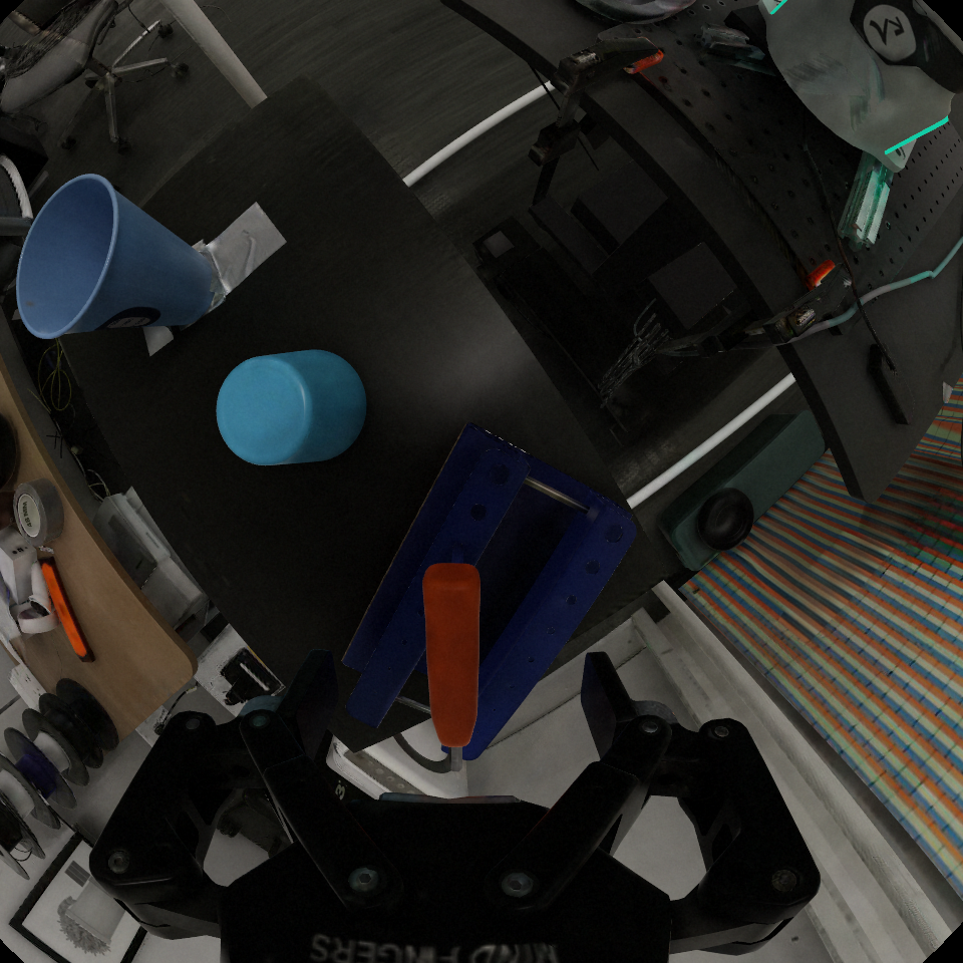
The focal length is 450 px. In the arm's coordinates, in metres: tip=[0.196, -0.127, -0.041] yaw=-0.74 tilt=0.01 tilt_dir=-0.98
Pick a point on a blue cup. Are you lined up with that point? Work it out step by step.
Blue cup: pixel (119, 263)
Spot straight below the gripper: (459, 650)
Gap right in the image: about -0.169 m
Gap up in the image: about 0.166 m
Image right, in the arm's axes = (cos(yaw), sin(yaw)) = (cos(-0.74), sin(-0.74)) = (0.738, -0.674)
Image up, in the arm's axes = (-sin(yaw), cos(yaw)) = (0.674, 0.738)
Move = gap right * image right + gap up * image up = -0.169 * (0.738, -0.674) + 0.166 * (0.674, 0.738) = (-0.013, 0.236) m
Goal = tip + move = (0.196, -0.127) + (-0.013, 0.236) = (0.183, 0.109) m
Distance to move = sqrt((-0.013)^2 + 0.236^2) = 0.236 m
Lined up (within 0.02 m)? 0.236 >= 0.02, so no
